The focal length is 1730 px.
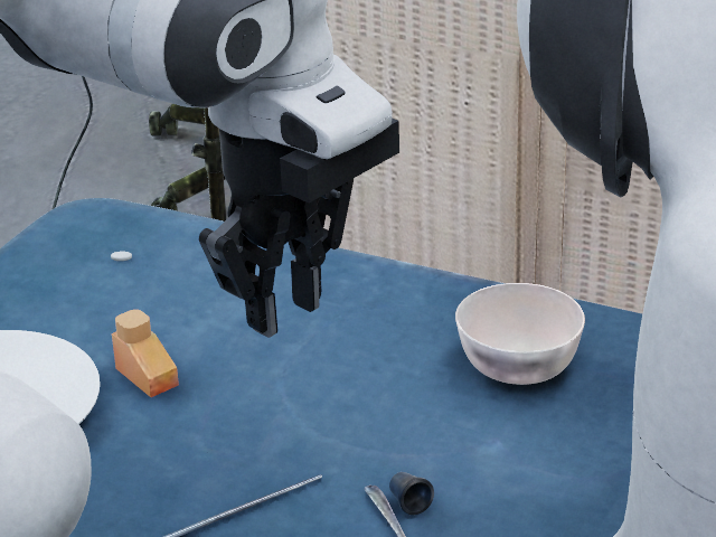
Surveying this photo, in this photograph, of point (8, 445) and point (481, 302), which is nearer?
point (8, 445)

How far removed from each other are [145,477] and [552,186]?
1.020m

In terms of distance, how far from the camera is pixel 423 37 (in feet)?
7.762

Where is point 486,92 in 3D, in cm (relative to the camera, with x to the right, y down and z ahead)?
(17.4, -23.9, 234.5)

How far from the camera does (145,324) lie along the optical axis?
1585mm

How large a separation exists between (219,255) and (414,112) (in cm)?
126.5

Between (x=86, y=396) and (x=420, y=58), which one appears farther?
(x=420, y=58)

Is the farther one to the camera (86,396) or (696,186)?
(86,396)

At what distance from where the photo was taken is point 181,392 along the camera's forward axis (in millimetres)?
1588

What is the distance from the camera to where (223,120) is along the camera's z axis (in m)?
1.168

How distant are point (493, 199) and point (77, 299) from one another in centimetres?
84.7

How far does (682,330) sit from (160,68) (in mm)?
525

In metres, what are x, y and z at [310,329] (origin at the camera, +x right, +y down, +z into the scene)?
(-0.046, 0.059, 1.669)

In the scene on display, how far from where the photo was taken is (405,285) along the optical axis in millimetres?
1731

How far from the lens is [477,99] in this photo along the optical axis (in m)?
2.359

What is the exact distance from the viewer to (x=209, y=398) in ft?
5.176

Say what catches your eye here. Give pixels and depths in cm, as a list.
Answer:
- orange block [140, 354]: 158.2 cm
- small black container [415, 499]: 143.7 cm
- bowl [510, 316]: 163.5 cm
- silver fork [383, 507]: 142.8 cm
- thin silver stick [198, 526]: 141.8 cm

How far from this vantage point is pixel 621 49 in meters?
0.605
